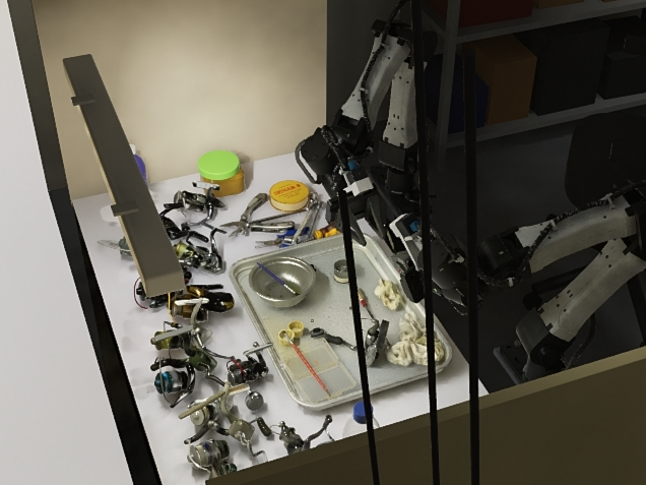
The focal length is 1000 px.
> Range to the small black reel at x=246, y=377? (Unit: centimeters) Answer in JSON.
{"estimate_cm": 178}
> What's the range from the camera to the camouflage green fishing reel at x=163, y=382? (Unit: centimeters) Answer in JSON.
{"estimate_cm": 176}
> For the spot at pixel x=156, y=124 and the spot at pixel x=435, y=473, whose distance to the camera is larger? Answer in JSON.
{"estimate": "spot at pixel x=156, y=124"}
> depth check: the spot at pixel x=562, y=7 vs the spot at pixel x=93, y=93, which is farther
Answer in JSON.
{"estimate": "spot at pixel x=562, y=7"}
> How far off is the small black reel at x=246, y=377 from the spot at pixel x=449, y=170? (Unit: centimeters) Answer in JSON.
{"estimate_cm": 201}
